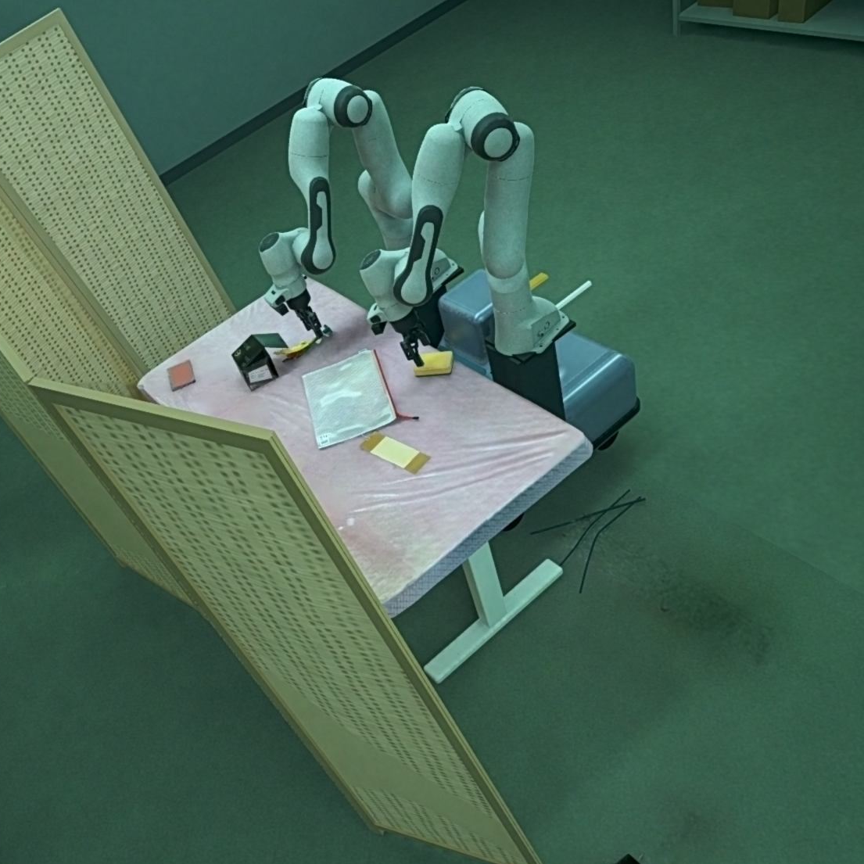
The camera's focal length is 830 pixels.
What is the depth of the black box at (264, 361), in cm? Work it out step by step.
Physical size ≈ 15.4 cm
Edge pixels: (250, 335), (274, 379)
Size in the image = sqrt((274 - 250)^2 + (379 - 335)^2) = 50 px
Distance = focal length * physical size / size in the image = 830 * 15.4 / 50 = 255.6 cm
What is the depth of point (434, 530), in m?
2.04
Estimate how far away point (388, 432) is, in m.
2.32
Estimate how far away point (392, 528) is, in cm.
208.5
